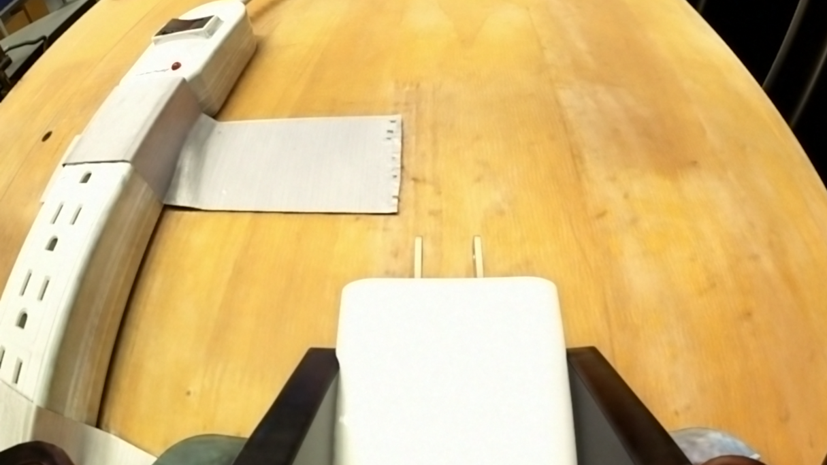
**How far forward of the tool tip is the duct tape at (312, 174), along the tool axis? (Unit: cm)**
7.2 cm

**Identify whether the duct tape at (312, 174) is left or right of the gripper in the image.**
left

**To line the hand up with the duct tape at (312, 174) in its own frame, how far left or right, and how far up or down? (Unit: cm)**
left: 4.7 cm and up: 3.8 cm

